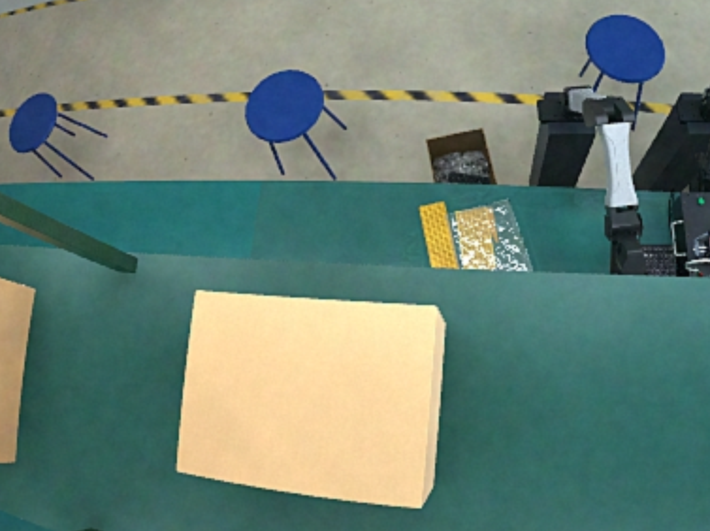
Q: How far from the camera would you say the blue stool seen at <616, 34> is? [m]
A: About 1.90m.
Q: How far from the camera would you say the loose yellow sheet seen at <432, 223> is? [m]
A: About 1.58m.
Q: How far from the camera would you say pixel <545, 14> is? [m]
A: About 2.46m.
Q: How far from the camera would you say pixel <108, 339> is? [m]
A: About 1.20m.
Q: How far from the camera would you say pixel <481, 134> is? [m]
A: About 2.08m.
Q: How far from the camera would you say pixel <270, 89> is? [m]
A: About 2.14m.
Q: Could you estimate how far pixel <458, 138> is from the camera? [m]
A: Maybe 2.09m.
